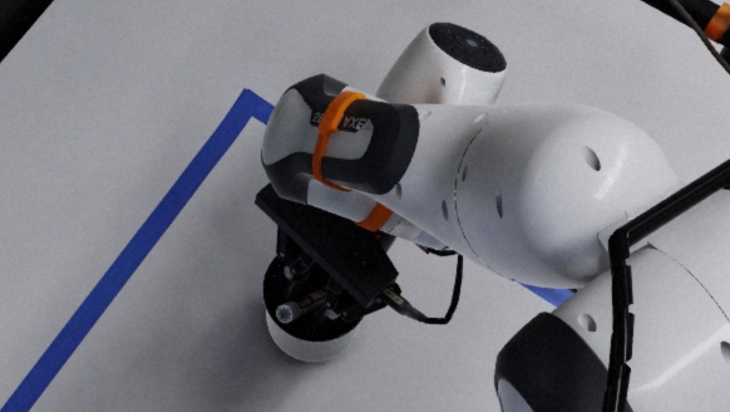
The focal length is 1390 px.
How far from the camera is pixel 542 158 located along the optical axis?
74.0cm

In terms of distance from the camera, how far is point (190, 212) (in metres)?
1.458

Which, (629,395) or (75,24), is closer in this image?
(629,395)

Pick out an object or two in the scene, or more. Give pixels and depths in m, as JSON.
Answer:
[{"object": "marker", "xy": [296, 308], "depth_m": 1.317}]

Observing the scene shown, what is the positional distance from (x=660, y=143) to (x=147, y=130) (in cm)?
55.7

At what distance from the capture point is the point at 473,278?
57.23 inches

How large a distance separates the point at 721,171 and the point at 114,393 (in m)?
0.809

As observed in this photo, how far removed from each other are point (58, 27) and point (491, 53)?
0.614 metres

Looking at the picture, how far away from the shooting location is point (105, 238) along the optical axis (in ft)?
4.726

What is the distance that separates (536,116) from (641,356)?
0.550ft

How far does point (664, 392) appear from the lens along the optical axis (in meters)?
0.669

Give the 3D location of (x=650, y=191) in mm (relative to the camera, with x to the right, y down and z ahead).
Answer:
(150, -8, 737)

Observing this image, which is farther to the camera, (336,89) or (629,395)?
(336,89)

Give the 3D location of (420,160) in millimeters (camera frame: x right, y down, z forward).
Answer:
(35, -28, 864)

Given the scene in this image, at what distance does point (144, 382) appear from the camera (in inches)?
54.54

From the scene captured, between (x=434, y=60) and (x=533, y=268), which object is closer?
(x=533, y=268)

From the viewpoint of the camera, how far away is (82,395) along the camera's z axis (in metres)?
1.376

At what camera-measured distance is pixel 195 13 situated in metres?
1.549
